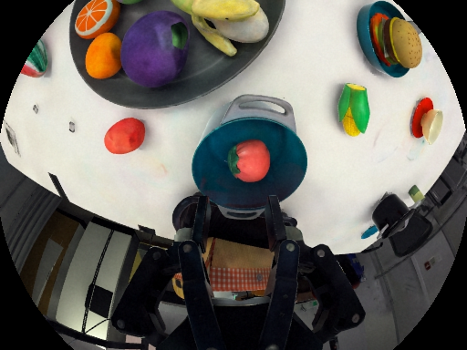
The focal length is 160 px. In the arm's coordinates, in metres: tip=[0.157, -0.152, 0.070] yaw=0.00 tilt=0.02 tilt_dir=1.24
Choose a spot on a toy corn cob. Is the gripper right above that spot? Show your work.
Toy corn cob: at (353, 97)
Where the gripper would land: (235, 136)
Offset right in the picture ≈ 0.141 m
Offset up in the picture ≈ 0.077 m
Picture right, in the arm's axes = (cos(yaw), sin(yaw)) = (cos(0.00), sin(0.00)) = (1.000, 0.000)
Picture up, in the arm's axes = (-sin(yaw), cos(yaw)) = (0.000, 1.000)
Move = offset right * picture right + offset up * picture up = 0.141 * (1.000, 0.000) + 0.077 * (0.000, 1.000) = (0.141, 0.077) m
Goal = tip + move = (0.157, -0.152) + (0.141, 0.077) = (0.298, -0.075) m
Distance to move = sqrt(0.141^2 + 0.077^2) = 0.161 m
Lined up (within 0.02 m)? 0.161 >= 0.02, so no
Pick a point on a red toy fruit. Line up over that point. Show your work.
Red toy fruit: at (255, 157)
Where the gripper would land: (235, 136)
Offset right in the picture ≈ 0.023 m
Offset up in the picture ≈ -0.007 m
Picture right, in the arm's axes = (cos(yaw), sin(yaw)) = (cos(0.00), sin(0.00)) = (1.000, 0.000)
Picture up, in the arm's axes = (-sin(yaw), cos(yaw)) = (0.000, 1.000)
Move = offset right * picture right + offset up * picture up = 0.023 * (1.000, 0.000) + (-0.007) * (0.000, 1.000) = (0.023, -0.007) m
Goal = tip + move = (0.157, -0.152) + (0.023, -0.007) = (0.180, -0.159) m
Distance to move = sqrt(0.023^2 + (-0.007)^2) = 0.024 m
Already lined up (within 0.02 m)? 0.024 >= 0.02, so no
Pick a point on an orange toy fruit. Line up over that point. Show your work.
Orange toy fruit: at (109, 61)
Where the gripper would land: (235, 136)
Offset right in the picture ≈ -0.134 m
Offset up in the picture ≈ 0.120 m
Picture right, in the arm's axes = (cos(yaw), sin(yaw)) = (cos(0.00), sin(0.00)) = (1.000, 0.000)
Picture up, in the arm's axes = (-sin(yaw), cos(yaw)) = (0.000, 1.000)
Move = offset right * picture right + offset up * picture up = -0.134 * (1.000, 0.000) + 0.120 * (0.000, 1.000) = (-0.134, 0.120) m
Goal = tip + move = (0.157, -0.152) + (-0.134, 0.120) = (0.023, -0.032) m
Distance to move = sqrt((-0.134)^2 + 0.120^2) = 0.180 m
Already lined up (within 0.02 m)? 0.180 >= 0.02, so no
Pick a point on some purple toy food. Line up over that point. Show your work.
Purple toy food: at (147, 49)
Where the gripper would land: (235, 136)
Offset right in the picture ≈ -0.074 m
Offset up in the picture ≈ 0.116 m
Picture right, in the arm's axes = (cos(yaw), sin(yaw)) = (cos(0.00), sin(0.00)) = (1.000, 0.000)
Picture up, in the arm's axes = (-sin(yaw), cos(yaw)) = (0.000, 1.000)
Move = offset right * picture right + offset up * picture up = -0.074 * (1.000, 0.000) + 0.116 * (0.000, 1.000) = (-0.074, 0.116) m
Goal = tip + move = (0.157, -0.152) + (-0.074, 0.116) = (0.083, -0.036) m
Distance to move = sqrt((-0.074)^2 + 0.116^2) = 0.138 m
Already lined up (within 0.02 m)? 0.138 >= 0.02, so no
